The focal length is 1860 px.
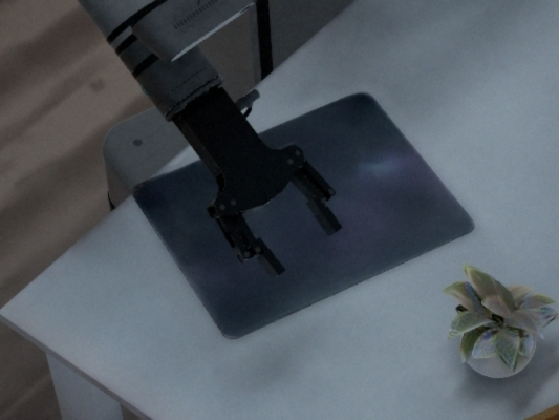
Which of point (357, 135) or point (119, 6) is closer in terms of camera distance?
point (119, 6)

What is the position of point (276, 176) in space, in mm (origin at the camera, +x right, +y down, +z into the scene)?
(-3, -26, 1475)

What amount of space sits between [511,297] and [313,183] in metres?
0.209

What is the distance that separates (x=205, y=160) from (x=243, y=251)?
0.082 m

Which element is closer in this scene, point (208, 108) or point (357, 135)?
point (208, 108)

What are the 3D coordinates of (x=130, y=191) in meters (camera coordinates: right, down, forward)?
(-0.194, -0.024, 2.416)

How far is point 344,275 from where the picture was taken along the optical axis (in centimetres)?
167.4

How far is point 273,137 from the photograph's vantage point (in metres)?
1.793

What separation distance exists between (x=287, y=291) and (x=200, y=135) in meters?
0.250

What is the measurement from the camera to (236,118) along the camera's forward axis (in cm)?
147.7

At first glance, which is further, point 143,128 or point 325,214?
point 143,128

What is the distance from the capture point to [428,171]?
175.4cm

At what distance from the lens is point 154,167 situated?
2.422m

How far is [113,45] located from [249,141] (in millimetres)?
131

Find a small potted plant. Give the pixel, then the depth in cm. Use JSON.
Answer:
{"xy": [512, 317], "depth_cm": 155.5}

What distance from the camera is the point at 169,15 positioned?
1385 millimetres

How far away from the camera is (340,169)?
1.760 meters

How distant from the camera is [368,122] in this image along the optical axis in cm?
180.0
